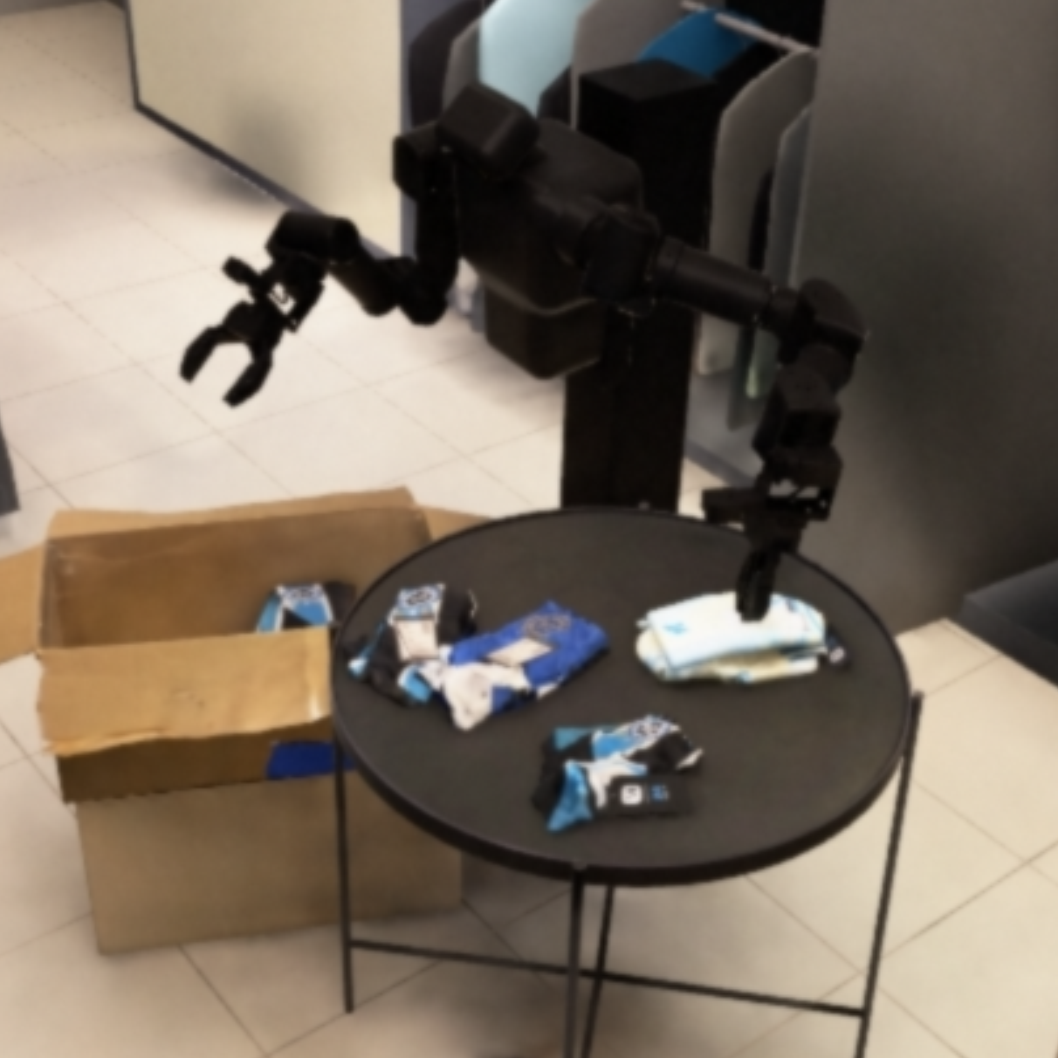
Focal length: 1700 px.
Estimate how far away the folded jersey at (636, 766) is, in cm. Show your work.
True span ≈ 21.6 cm
Opposite edges: (539, 782), (703, 756)
Apparent span = sqrt((703 - 539)^2 + (782 - 756)^2) = 166 px
Depth = focal length * true span / apparent span = 1700 * 21.6 / 166 = 221.2 cm
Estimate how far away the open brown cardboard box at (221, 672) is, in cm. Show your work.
True span ≈ 46.7 cm
Opposite edges: (210, 508), (230, 782)
Apparent span = sqrt((230 - 210)^2 + (782 - 508)^2) = 275 px
Depth = focal length * true span / apparent span = 1700 * 46.7 / 275 = 288.7 cm
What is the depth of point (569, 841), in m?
2.058
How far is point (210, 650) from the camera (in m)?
2.535
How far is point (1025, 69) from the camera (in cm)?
304.1
